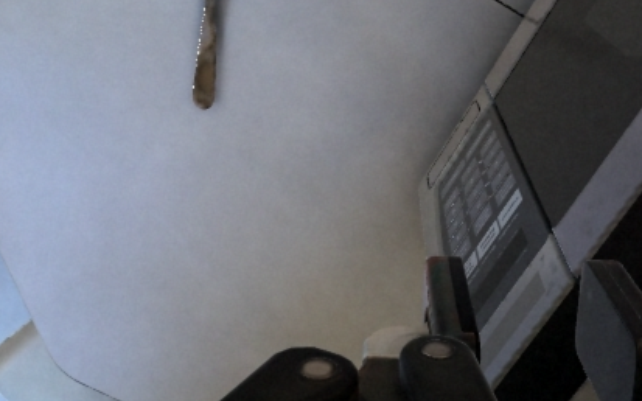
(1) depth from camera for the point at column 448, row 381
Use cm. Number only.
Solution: 11
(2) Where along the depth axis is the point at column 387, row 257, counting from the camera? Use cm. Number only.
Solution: 63
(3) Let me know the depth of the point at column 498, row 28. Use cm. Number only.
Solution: 55
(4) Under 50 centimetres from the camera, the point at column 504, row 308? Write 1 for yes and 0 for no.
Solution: 1
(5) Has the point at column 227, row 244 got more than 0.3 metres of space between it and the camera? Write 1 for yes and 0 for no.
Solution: 1
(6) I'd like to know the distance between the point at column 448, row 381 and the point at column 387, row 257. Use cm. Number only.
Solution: 52
